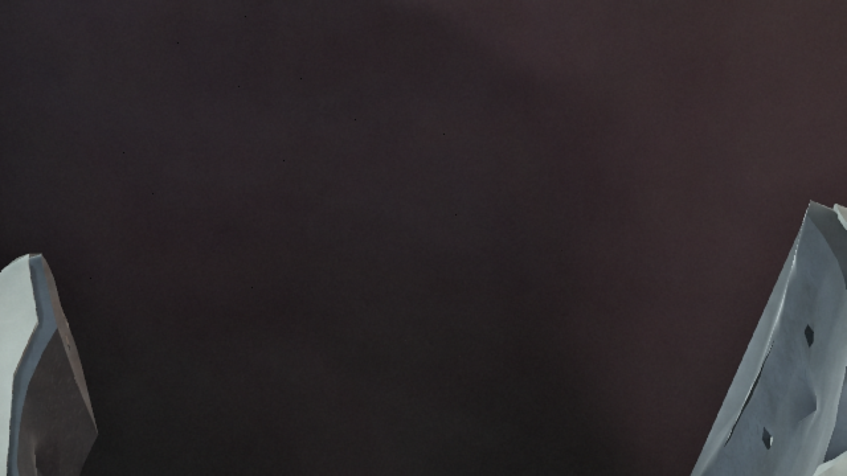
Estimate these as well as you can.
Estimate the distance from the fingertips to the spot at column 367, row 277. Answer: 0.9 in
Check: the spot at column 152, row 295 lies to the left of the end effector? Yes or no? Answer: yes
Where is the spot at column 612, row 99 left-right relative to the gripper fingers, and how far? Answer: right by 1.2 in
Along the approach vector, what's the offset from the TCP to the spot at column 612, row 99? Answer: 0.8 in
